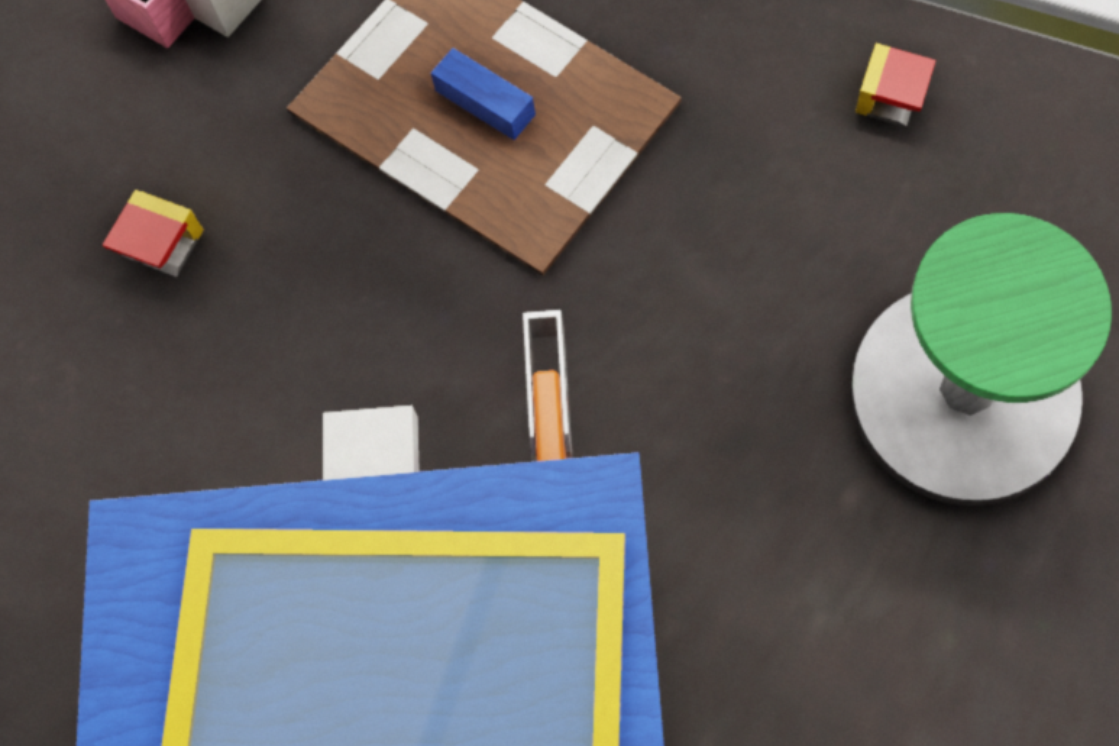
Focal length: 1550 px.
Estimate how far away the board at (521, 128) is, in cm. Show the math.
Real size ≈ 14.0 cm
Endpoints: (361, 25), (613, 187)
Size in pixels = sqrt((613 - 361)^2 + (187 - 25)^2) = 300 px
Depth = focal length * real size / size in pixels = 1550 * 14.0 / 300 = 72.3 cm
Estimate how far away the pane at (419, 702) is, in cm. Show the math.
Real size ≈ 14.0 cm
Endpoints: (168, 700), (619, 705)
Size in pixels = sqrt((619 - 168)^2 + (705 - 700)^2) = 451 px
Depth = focal length * real size / size in pixels = 1550 * 14.0 / 451 = 48.1 cm
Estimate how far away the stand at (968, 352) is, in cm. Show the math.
Real size ≈ 9.0 cm
Endpoints: (874, 321), (1081, 390)
Size in pixels = sqrt((1081 - 874)^2 + (390 - 321)^2) = 218 px
Depth = focal length * real size / size in pixels = 1550 * 9.0 / 218 = 64.0 cm
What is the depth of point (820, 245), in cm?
67.5
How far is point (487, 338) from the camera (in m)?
0.652
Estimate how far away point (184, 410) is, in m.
0.634
